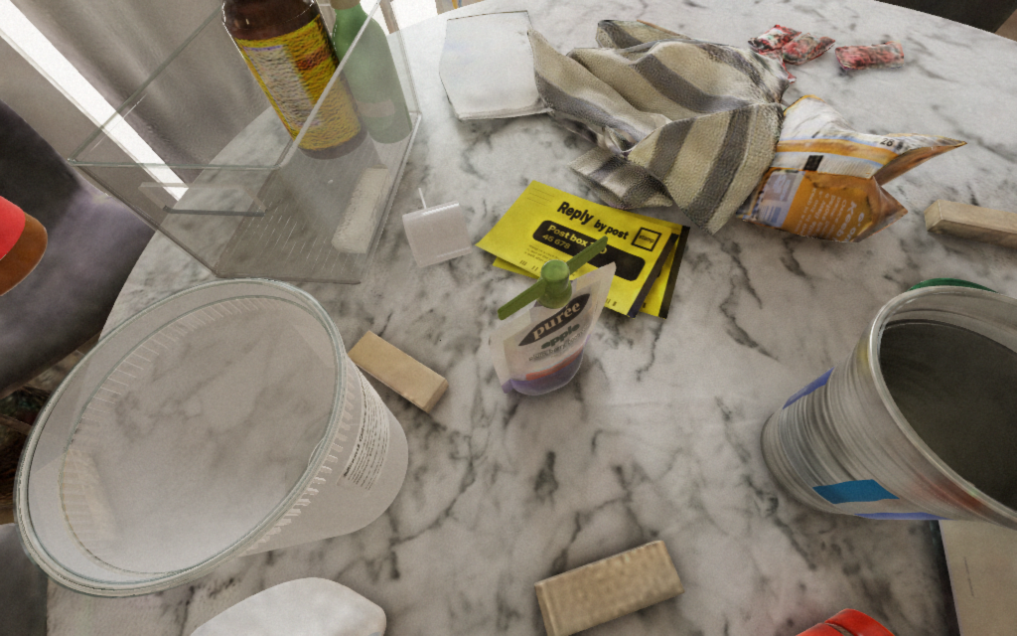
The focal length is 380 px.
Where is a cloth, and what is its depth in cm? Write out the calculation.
Location: (668, 90)
Edge pixels: (538, 90), (774, 154)
Apparent size = sqrt((774 - 538)**2 + (154 - 90)**2) = 245 px
Actual size ~ 24.5 cm
Depth = focal length * actual size / apparent size = 380 * 24.5 / 245 = 38.0 cm
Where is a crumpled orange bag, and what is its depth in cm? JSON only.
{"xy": [840, 202], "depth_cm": 29.0}
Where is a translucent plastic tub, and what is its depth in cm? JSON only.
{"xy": [198, 447], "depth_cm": 20.1}
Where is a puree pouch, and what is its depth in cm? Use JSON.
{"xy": [555, 337], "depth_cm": 21.7}
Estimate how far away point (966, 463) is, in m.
0.191
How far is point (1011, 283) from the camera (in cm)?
30.1
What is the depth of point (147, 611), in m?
0.228
